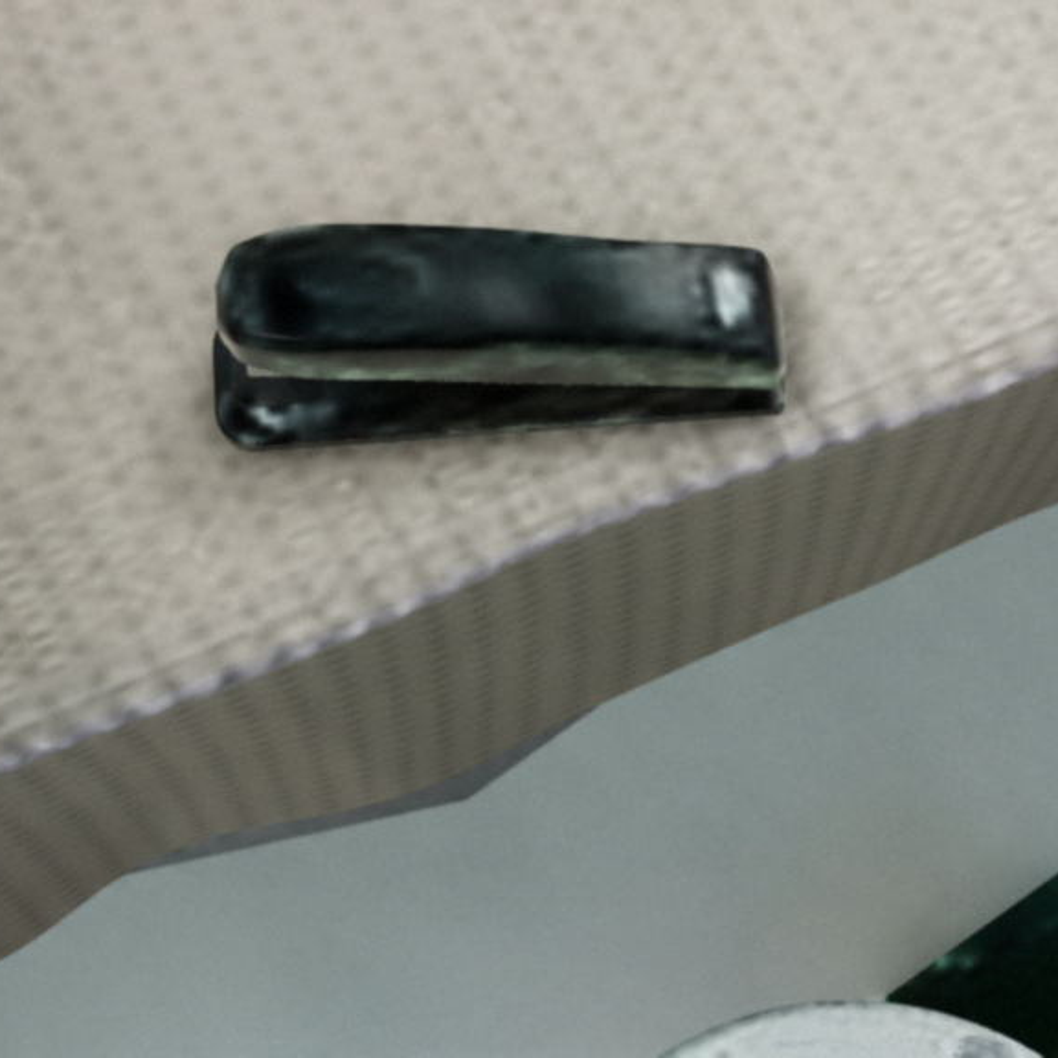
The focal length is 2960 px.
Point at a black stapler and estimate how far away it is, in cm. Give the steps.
Position in the image: (417, 296)
Edges: (213, 343), (780, 303)
Size in the image = √((780 − 213)² + (343 − 303)²) = 568 px
Physical size ≈ 11.8 cm
Depth = focal length × physical size ÷ size in the image = 2960 × 11.8 ÷ 568 = 61.5 cm
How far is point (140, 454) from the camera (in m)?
0.633
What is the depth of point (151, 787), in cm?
68.4
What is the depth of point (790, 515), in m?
0.684
